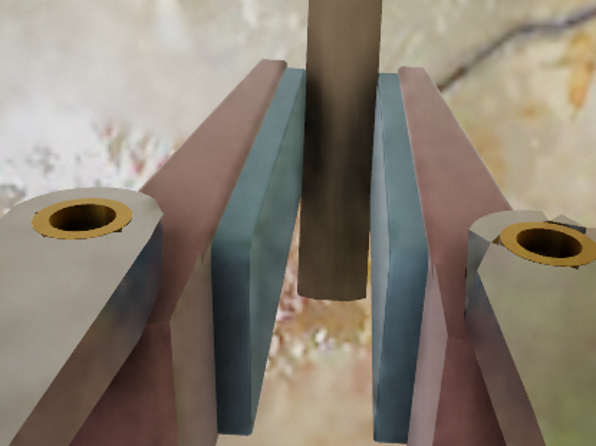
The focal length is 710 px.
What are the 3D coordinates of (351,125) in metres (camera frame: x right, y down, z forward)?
(0.008, -0.015, 0.107)

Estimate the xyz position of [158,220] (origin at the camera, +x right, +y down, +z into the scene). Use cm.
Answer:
(-0.9, 0.0, 4.6)

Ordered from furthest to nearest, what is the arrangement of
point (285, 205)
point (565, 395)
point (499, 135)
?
point (499, 135) → point (285, 205) → point (565, 395)

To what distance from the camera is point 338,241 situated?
109 mm

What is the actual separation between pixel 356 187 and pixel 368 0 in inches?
1.10

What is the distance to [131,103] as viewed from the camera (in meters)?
0.241

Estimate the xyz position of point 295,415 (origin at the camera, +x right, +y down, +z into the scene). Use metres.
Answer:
(-0.001, 0.068, 0.247)

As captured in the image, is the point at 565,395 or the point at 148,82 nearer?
the point at 565,395

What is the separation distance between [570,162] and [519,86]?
31 millimetres

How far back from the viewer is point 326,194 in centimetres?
10.8

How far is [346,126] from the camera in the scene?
107mm

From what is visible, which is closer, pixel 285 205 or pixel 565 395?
pixel 565 395

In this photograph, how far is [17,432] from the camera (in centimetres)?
2.8

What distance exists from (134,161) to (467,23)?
0.120m

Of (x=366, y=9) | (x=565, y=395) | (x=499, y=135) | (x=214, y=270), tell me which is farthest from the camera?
(x=499, y=135)

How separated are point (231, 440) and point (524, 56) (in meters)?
0.165

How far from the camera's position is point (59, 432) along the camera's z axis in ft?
0.104

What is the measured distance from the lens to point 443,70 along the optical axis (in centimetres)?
23.1

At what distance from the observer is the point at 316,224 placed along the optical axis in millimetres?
109

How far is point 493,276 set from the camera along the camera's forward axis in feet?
0.129

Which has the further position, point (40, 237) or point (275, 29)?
point (275, 29)

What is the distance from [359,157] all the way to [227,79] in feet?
0.456

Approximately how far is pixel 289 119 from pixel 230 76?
0.159 metres
